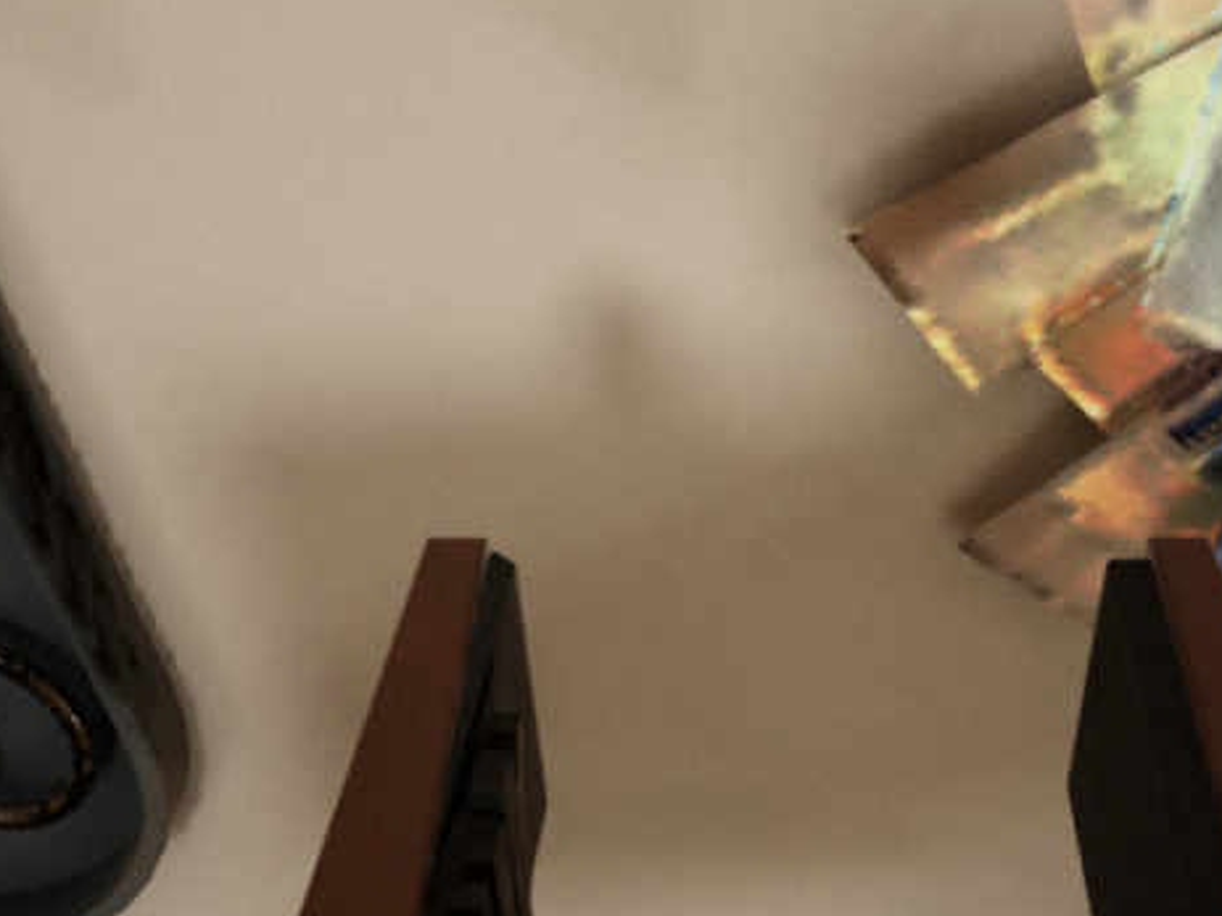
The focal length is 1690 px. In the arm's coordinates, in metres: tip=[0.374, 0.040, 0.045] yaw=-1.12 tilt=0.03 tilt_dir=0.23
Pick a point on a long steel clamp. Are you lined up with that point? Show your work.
Long steel clamp: at (19, 666)
Where the gripper would land: (793, 291)
Error right in the image ≈ -0.086 m
Error up in the image ≈ -0.043 m
Image right, in the arm's axes = (cos(yaw), sin(yaw)) = (cos(-1.12), sin(-1.12)) = (0.436, -0.900)
Image up, in the arm's axes = (-sin(yaw), cos(yaw)) = (0.900, 0.436)
Move = error right × image right + error up × image up = -0.086 × (0.436, -0.900) + (-0.043) × (0.900, 0.436) = (-0.076, 0.059) m
Target = tip + move = (0.374, 0.040) + (-0.076, 0.059) = (0.298, 0.099) m
Length of the move = √((-0.076)² + 0.059²) = 0.096 m
Lined up (within 0.02 m)? 0.096 ≥ 0.02, so no
